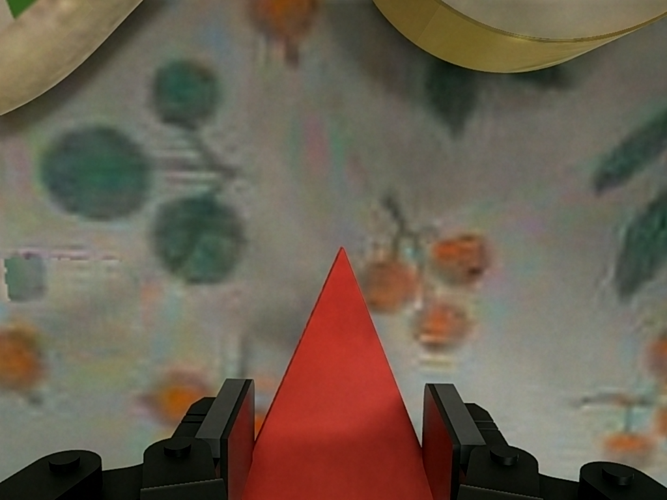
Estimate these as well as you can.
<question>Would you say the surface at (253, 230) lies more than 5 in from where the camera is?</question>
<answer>yes</answer>
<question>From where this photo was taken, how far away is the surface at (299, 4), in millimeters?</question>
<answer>roughly 193 mm</answer>
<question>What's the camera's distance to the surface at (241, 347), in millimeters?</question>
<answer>roughly 209 mm</answer>
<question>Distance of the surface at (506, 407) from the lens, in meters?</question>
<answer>roughly 0.211 m</answer>
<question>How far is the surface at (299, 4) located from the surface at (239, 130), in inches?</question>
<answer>roughly 1.7 in</answer>
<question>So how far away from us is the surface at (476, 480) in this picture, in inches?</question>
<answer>roughly 4.1 in</answer>
